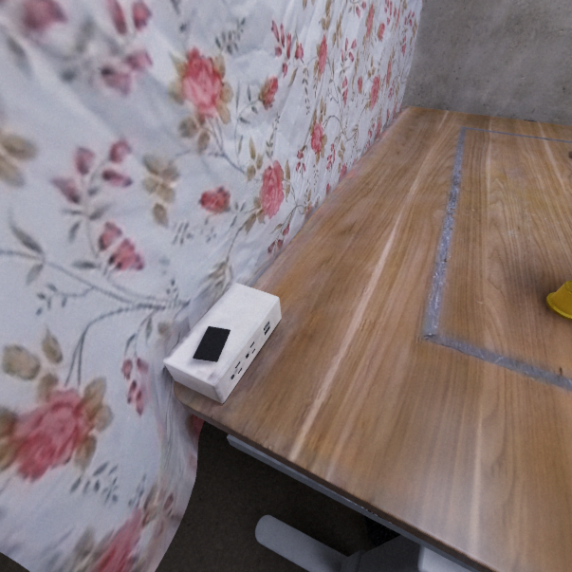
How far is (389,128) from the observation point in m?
1.037

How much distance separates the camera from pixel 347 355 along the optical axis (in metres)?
0.373

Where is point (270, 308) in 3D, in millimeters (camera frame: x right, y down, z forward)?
(-16, 29, 374)

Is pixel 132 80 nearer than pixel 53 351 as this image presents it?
No

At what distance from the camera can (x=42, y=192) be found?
0.741ft

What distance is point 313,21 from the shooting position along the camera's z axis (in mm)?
451

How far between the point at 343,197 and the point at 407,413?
0.500 metres

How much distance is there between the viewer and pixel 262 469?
1053 mm

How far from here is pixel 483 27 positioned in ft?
3.322

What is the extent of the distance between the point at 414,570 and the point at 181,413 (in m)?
0.319

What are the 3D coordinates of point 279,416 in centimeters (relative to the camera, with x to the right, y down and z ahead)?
(-0.5, 14.5, 32.3)

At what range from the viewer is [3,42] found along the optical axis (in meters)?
0.190

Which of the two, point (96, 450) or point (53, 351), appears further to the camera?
point (96, 450)

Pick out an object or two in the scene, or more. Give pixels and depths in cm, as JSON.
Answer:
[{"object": "yellow container", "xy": [568, 295], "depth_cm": 38.3}, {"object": "white power strip", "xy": [214, 344], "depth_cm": 33.7}]

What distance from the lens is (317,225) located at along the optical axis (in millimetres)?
594

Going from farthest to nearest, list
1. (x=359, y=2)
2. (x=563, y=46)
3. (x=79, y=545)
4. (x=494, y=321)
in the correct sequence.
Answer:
(x=563, y=46) → (x=359, y=2) → (x=494, y=321) → (x=79, y=545)

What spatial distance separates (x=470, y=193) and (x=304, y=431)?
67.7 centimetres

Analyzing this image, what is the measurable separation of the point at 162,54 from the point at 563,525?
53.9 cm
